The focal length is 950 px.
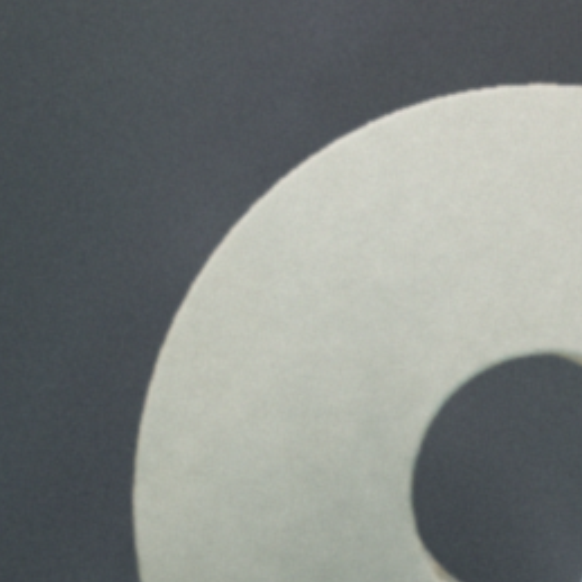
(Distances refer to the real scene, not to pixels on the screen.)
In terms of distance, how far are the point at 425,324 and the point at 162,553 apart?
0.05 m

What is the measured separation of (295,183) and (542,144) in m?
0.04

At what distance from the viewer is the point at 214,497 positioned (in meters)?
0.14

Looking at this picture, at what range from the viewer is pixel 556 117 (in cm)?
14.2

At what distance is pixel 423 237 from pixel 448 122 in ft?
0.06

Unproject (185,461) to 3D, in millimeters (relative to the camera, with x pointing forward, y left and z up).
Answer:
(142, 15, -25)

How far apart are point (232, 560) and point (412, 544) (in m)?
0.03

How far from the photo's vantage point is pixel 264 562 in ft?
0.46

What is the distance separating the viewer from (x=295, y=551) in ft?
0.46

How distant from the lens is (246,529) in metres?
0.14

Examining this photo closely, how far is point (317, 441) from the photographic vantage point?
141mm

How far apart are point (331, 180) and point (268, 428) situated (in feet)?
0.12

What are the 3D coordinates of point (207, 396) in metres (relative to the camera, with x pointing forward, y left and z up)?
(0.142, 0.012, -0.015)

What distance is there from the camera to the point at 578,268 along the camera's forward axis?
14.1 centimetres

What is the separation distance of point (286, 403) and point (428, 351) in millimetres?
22

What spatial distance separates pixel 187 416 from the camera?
142 mm

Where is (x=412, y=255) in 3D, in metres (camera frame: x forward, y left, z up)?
(0.142, -0.018, 0.005)

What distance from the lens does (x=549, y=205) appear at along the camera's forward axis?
0.463ft
